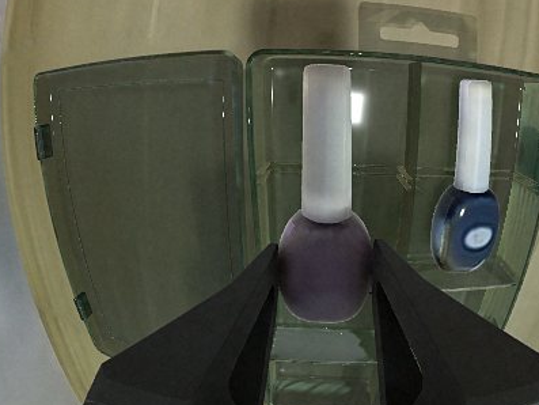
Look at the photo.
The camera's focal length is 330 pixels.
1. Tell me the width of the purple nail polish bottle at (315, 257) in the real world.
3.2 cm
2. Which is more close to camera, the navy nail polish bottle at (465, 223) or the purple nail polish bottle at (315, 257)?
The purple nail polish bottle, I think.
